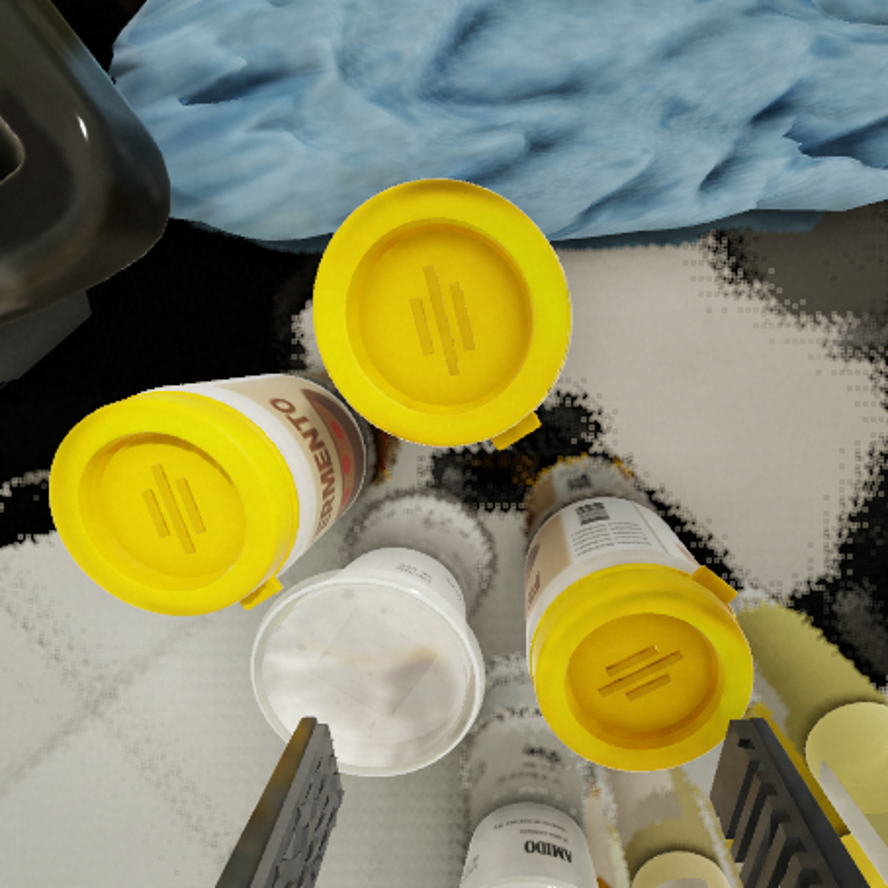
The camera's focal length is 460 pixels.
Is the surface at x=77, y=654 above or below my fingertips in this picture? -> In the picture, the surface at x=77, y=654 is above the fingertips.
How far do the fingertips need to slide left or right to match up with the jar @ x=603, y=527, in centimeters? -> From here, 2.3cm to the right.
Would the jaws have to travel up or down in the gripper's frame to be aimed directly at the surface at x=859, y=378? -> Move the gripper up.
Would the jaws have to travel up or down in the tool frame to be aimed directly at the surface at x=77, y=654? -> Move the gripper down.
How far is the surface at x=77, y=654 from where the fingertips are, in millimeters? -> 202mm in a straight line.
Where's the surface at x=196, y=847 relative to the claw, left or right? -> It's left for the surface at x=196, y=847.
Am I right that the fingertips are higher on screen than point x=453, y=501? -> No.
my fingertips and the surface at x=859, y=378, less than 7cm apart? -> no
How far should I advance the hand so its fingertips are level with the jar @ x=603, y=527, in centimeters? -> Still 5.4cm.
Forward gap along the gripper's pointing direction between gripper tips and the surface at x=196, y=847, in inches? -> Roughly 2.3in ahead of the tips.
